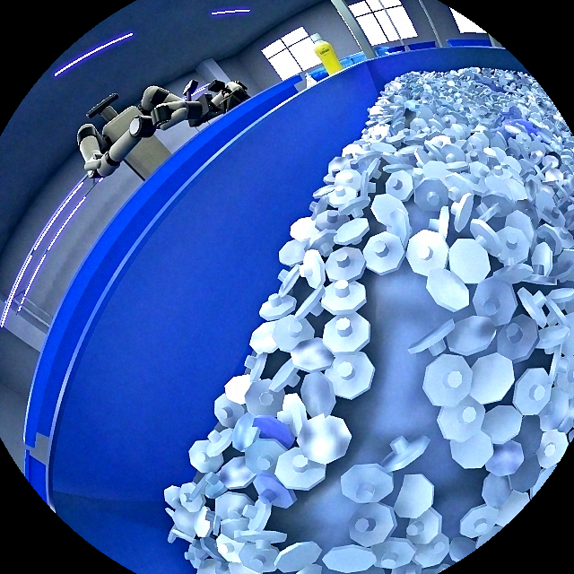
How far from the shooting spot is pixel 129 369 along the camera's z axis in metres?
0.069

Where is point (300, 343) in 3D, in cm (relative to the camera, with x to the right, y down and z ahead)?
(0.4, 1.8, 6.9)

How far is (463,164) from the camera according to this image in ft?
0.204

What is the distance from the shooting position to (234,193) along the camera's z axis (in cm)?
9.8

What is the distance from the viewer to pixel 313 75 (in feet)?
2.355

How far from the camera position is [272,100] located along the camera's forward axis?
0.232 metres

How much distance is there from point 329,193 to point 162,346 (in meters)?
0.098

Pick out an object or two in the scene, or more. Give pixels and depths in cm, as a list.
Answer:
- yellow drink bottle (326,51): 43.2 cm

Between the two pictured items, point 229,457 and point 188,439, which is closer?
point 229,457

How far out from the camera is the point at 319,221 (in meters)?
0.084

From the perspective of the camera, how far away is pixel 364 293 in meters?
0.063

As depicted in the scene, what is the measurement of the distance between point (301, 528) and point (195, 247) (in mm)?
111

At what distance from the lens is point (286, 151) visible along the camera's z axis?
0.120 metres

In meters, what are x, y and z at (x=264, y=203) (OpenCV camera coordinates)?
(-0.012, -0.045, 0.114)

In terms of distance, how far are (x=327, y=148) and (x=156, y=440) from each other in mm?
226

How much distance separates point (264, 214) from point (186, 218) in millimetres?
46

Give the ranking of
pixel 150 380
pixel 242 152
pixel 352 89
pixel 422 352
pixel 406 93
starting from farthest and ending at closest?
pixel 352 89 → pixel 406 93 → pixel 242 152 → pixel 150 380 → pixel 422 352

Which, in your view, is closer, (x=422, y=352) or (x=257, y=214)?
(x=422, y=352)
